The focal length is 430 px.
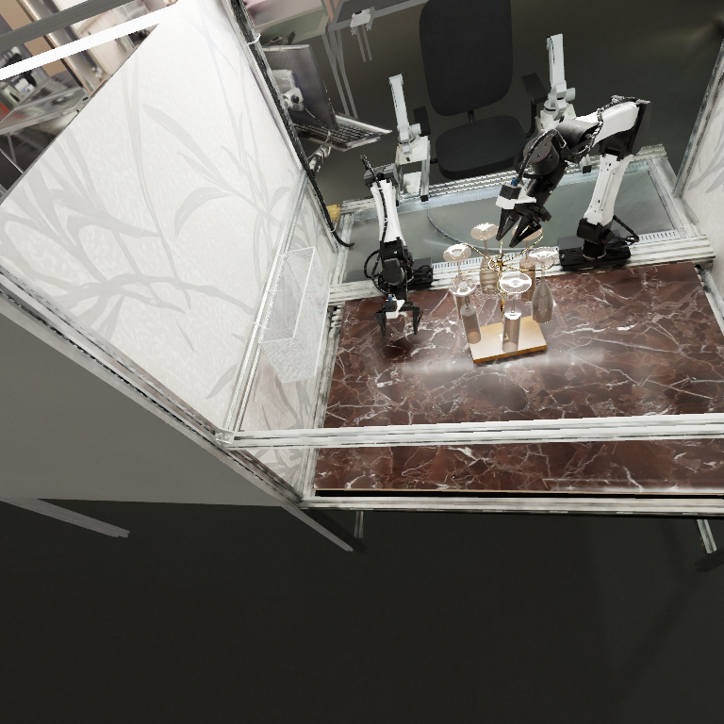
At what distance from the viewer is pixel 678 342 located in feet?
3.811

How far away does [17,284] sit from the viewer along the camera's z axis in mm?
543

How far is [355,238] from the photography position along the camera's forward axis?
181.0cm

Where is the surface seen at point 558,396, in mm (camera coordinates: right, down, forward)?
(535, 94, 1171)

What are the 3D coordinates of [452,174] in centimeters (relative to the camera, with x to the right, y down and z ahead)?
(49.3, -102.4, 235.6)

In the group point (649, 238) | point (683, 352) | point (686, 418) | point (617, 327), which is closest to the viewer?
point (686, 418)

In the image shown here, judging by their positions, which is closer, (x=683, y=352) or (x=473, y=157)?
(x=683, y=352)

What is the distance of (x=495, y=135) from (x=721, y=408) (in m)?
1.949

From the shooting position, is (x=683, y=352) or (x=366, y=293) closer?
(x=683, y=352)

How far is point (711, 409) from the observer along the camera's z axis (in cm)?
104.5

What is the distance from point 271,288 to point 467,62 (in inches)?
77.54

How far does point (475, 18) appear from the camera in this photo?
2166 millimetres

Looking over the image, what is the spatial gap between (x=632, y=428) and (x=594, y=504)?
16.65 inches

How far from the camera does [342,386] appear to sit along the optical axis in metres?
1.391

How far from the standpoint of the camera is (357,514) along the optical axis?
1763 mm

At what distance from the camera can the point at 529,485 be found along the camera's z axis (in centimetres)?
106.5

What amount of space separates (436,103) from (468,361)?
1.856 metres
